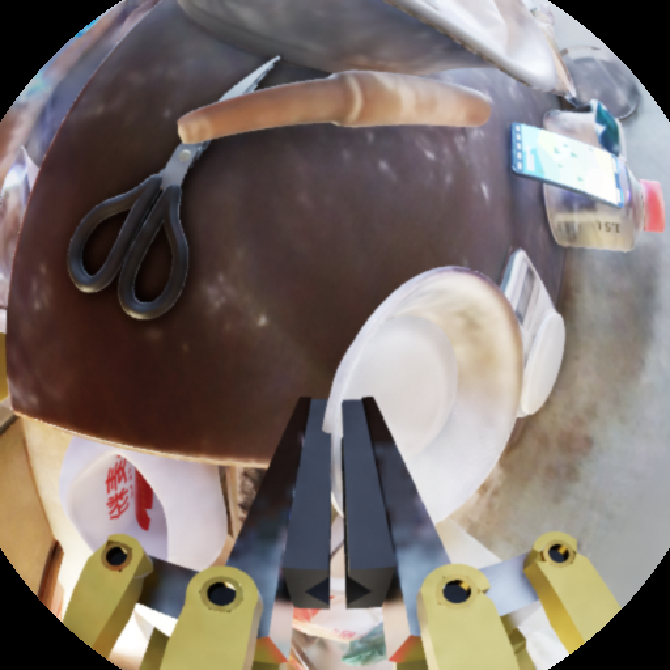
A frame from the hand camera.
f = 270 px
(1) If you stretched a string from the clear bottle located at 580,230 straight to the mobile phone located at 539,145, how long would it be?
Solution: 12.7 cm
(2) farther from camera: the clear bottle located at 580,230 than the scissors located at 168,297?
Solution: yes
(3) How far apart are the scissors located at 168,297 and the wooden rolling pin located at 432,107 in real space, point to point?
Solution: 20.3 cm
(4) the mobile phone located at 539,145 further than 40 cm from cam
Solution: no
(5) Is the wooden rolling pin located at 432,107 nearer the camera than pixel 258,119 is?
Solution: no
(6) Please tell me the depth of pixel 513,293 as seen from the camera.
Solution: 23.5 cm
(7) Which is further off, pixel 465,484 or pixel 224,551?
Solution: pixel 224,551
